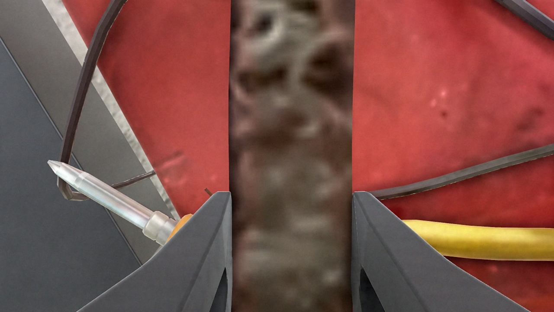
Prompt: How far is the dark grey electric cable at (69, 128) located from the surface at (540, 258)?
Response: 0.166 m

Prompt: What's the camera depth reading for the dark grey electric cable at (69, 128)?
Response: 0.187 m

Prompt: What is the depth value of the surface at (305, 251)?
Response: 0.105 m

Prompt: The surface at (132, 145) nearer to the lens than the surface at (540, 258)?
Response: no

Prompt: Give the 3D distance separating the surface at (272, 87) and the surface at (39, 190).
Response: 0.534 m

